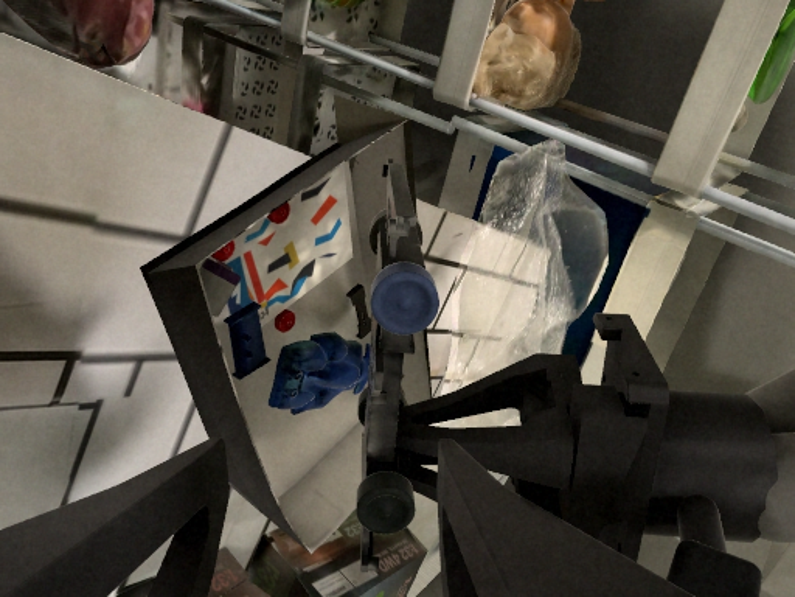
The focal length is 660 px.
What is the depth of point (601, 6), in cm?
98.3
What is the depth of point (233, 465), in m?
0.41
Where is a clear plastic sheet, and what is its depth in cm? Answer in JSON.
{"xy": [545, 279], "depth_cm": 68.4}
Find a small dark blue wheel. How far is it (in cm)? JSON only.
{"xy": [402, 311], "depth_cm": 20.8}
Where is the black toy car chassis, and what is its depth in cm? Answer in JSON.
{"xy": [376, 406], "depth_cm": 24.1}
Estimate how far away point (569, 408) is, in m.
0.24
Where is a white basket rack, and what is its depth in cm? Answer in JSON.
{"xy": [497, 111], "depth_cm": 67.7}
